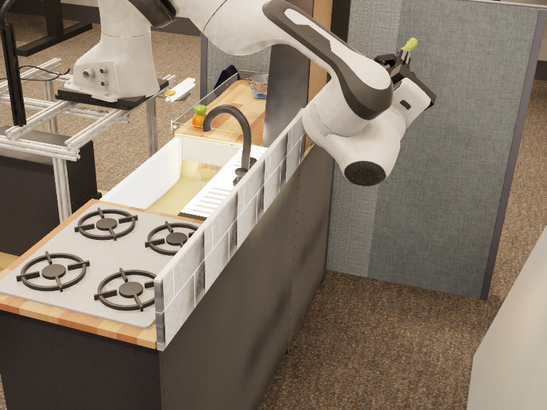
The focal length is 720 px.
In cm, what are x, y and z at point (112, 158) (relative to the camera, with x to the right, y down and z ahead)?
(-59.8, -17.4, 266.1)

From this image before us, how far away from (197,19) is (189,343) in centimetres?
53.5

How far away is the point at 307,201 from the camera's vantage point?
1.615 meters

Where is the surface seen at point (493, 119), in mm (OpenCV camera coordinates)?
(537, -210, 1748)

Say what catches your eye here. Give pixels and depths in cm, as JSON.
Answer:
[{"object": "steel pot", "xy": [262, 87], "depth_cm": 173.0}]

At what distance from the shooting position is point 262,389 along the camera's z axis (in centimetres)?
152.8

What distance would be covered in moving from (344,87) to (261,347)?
0.591m

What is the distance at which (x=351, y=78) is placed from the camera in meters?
1.123

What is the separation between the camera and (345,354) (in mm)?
1720

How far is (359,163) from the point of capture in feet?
3.879

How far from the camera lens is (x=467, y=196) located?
1.842m

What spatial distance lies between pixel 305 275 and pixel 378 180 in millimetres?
588

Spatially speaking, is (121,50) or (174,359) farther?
(121,50)

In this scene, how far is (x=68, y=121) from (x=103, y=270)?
2059mm

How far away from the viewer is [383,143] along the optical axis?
3.934 ft

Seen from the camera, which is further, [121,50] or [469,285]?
[469,285]

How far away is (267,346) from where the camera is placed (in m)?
1.501

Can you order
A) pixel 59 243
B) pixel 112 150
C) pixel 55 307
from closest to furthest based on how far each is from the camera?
pixel 55 307, pixel 59 243, pixel 112 150
